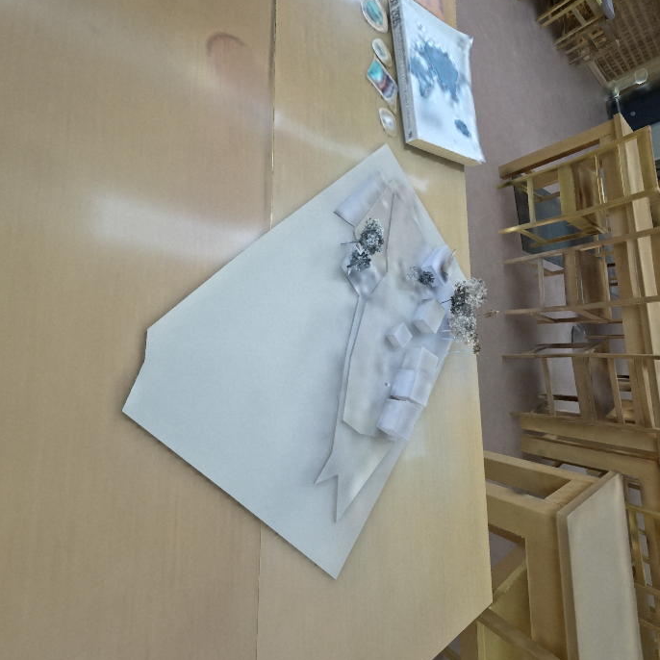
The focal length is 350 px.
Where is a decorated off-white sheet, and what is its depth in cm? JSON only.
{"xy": [286, 358], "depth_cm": 41.7}
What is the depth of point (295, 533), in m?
0.40
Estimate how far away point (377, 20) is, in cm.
61.6
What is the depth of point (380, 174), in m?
0.56
